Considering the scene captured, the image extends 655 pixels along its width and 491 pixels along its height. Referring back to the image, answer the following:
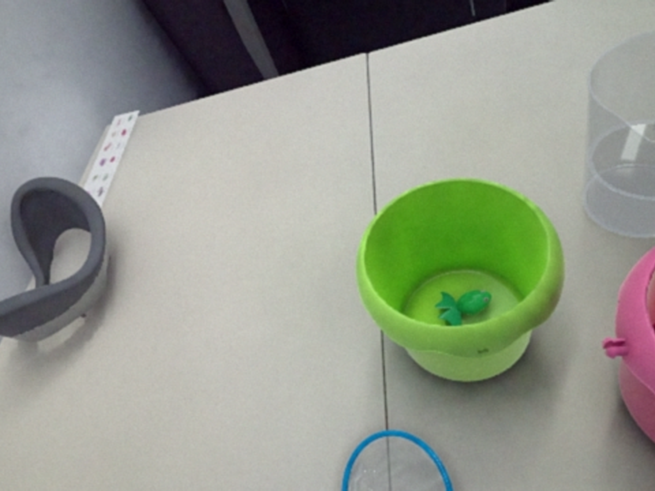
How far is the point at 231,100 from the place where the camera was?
620 mm

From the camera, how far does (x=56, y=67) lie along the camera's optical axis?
2.053 feet

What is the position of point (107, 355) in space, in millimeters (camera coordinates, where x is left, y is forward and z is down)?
(207, 419, 103)

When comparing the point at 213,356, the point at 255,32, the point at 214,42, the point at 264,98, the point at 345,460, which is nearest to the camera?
the point at 345,460

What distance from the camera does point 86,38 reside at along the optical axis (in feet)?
2.276

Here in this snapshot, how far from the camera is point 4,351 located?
1.524ft

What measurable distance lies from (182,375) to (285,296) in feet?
0.362

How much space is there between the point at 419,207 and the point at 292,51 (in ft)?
4.538

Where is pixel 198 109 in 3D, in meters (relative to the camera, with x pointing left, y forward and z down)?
(0.182, 0.632, -0.192)

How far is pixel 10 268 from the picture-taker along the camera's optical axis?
511 millimetres

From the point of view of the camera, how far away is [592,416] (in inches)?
10.90

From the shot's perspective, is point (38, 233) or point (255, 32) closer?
point (38, 233)

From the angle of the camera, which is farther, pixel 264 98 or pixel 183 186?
pixel 264 98

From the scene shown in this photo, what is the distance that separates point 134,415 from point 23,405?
129mm

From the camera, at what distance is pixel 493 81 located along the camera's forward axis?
1.576 feet

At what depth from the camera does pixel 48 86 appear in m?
0.606

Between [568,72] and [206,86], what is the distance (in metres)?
0.734
